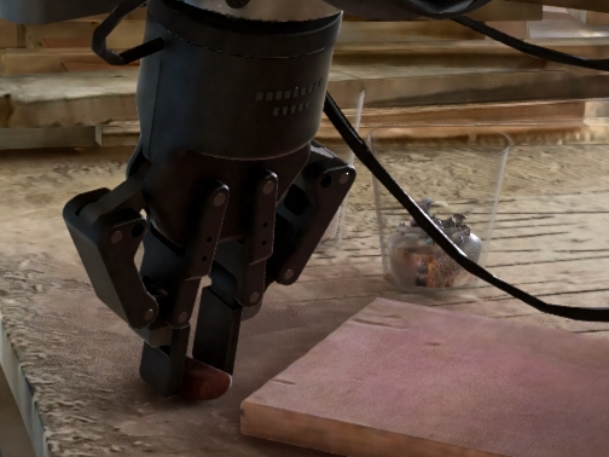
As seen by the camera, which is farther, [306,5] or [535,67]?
[535,67]

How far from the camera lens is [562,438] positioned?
90.1 centimetres

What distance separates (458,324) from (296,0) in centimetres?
22.0

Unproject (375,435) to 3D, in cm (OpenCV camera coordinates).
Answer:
(2.8, 8.2, 90.7)

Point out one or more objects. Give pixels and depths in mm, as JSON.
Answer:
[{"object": "reddish pink wooden board", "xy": [377, 376], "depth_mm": 957}, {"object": "weathered board", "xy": [537, 88], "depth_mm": 1342}, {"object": "dark red block", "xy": [201, 388], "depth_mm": 961}]

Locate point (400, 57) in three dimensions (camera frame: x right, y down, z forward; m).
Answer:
(0.056, -0.100, 1.341)

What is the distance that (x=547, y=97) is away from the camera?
52.98 inches

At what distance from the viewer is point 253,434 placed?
3.058 feet

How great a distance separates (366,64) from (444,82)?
4.9 cm

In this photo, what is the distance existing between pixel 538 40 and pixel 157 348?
18.61 inches

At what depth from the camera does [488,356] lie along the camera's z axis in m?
0.981

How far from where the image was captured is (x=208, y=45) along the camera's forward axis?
865mm

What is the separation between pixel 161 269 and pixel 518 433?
6.35 inches

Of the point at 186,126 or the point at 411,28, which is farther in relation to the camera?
the point at 411,28

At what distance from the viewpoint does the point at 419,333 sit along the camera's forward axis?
1.005 metres

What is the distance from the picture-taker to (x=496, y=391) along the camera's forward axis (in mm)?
945

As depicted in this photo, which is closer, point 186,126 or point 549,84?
point 186,126

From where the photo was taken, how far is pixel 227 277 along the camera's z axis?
96.8 cm
